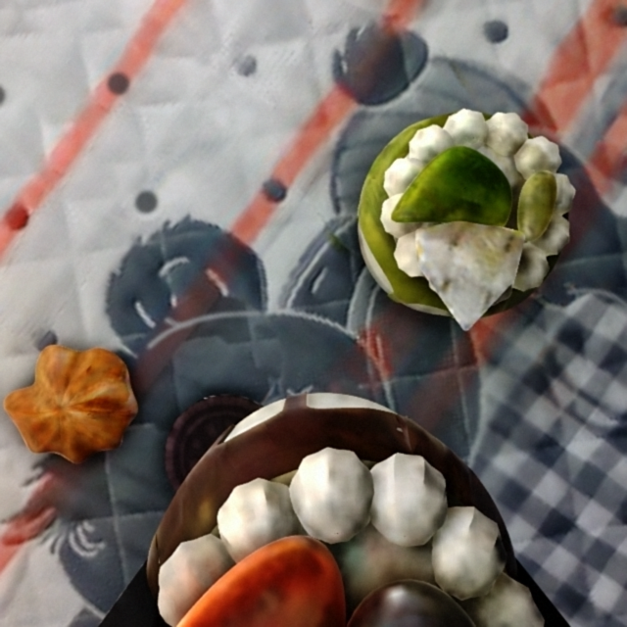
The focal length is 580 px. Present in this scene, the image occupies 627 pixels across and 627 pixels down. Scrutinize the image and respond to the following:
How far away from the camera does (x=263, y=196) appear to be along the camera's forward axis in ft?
0.71

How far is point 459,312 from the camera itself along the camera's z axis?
160 mm

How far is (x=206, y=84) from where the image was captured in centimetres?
21.7

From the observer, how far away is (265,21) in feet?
0.71

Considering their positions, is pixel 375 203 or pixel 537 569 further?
pixel 537 569

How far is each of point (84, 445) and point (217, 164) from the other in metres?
0.11

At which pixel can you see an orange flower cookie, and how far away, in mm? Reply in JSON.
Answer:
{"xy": [77, 396], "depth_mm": 203}

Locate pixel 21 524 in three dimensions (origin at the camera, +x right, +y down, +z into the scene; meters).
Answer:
(-0.109, 0.079, 0.215)

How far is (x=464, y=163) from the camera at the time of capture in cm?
16.3

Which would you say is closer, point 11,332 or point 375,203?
point 375,203

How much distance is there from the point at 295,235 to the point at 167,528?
135mm

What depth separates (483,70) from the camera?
0.22 m

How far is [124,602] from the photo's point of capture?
0.10 meters

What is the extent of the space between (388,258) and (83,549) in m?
0.15

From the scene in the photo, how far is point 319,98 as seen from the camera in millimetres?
217

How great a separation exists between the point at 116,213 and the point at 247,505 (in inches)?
6.35

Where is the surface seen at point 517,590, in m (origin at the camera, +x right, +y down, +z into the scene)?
(0.031, 0.042, 0.087)

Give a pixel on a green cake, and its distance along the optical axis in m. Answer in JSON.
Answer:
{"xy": [470, 193], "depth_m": 0.162}

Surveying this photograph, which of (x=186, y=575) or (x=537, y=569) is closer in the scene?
(x=186, y=575)
